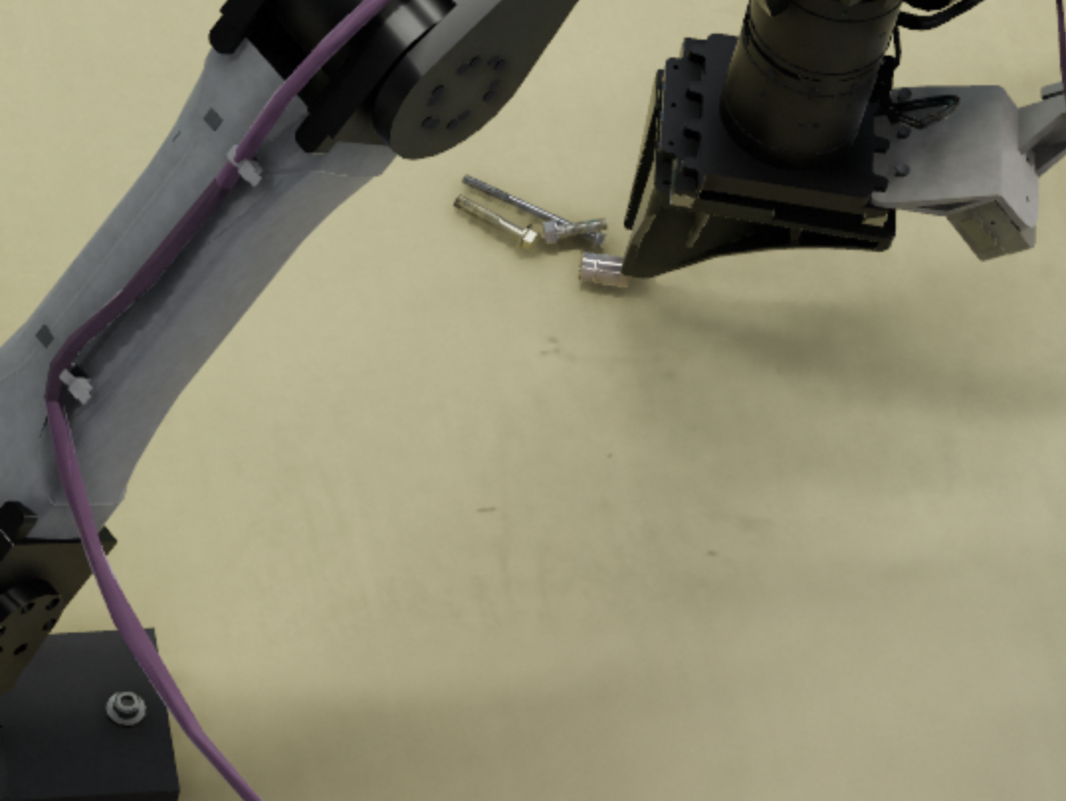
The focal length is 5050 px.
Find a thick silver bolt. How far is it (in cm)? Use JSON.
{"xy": [530, 238], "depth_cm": 211.7}
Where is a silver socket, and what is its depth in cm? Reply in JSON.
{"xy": [603, 274], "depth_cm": 211.3}
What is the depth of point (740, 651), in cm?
202.5
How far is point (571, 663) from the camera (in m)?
2.01
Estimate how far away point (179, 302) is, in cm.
175.8
